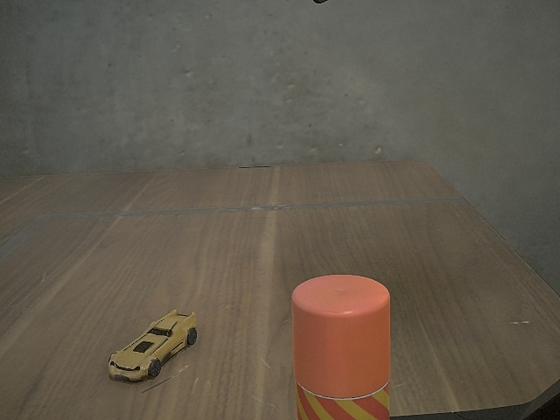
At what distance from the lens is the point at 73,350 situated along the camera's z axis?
44.2 cm

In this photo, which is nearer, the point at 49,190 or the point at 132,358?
the point at 132,358

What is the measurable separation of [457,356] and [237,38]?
0.642 metres

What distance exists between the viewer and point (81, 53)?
37.25 inches

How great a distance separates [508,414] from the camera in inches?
7.46

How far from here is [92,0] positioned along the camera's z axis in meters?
0.926

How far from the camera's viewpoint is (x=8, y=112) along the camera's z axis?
3.190 ft

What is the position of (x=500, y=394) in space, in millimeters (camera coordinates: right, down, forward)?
(122, 102, 368)

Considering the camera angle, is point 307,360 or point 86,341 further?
point 86,341

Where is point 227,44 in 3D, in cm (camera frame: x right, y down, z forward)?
(-7.5, -23.4, 93.7)

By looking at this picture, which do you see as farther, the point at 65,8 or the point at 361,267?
the point at 65,8

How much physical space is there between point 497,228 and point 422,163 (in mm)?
164

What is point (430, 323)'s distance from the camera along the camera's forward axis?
457mm

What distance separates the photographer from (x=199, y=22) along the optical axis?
3.050 feet

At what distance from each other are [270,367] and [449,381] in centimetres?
10.6

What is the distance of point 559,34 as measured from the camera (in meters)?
0.920

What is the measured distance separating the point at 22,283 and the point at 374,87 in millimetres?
572
